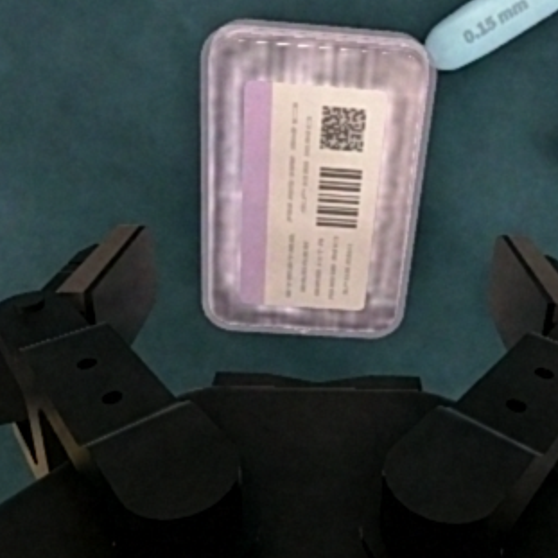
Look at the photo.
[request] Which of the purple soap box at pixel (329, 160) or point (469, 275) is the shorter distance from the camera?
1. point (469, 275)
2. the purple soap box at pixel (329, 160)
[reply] 2
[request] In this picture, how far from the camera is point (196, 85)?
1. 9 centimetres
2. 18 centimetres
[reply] 2
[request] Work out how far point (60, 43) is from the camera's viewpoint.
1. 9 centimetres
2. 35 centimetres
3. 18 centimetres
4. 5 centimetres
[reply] 3
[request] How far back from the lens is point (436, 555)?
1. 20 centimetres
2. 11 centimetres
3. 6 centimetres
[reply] 3
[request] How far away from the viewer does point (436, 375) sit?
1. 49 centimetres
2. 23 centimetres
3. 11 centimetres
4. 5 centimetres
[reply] 2
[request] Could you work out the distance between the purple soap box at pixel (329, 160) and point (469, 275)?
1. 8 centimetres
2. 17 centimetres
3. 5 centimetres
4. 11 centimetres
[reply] 1
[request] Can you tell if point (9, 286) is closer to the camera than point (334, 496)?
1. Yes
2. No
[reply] 2
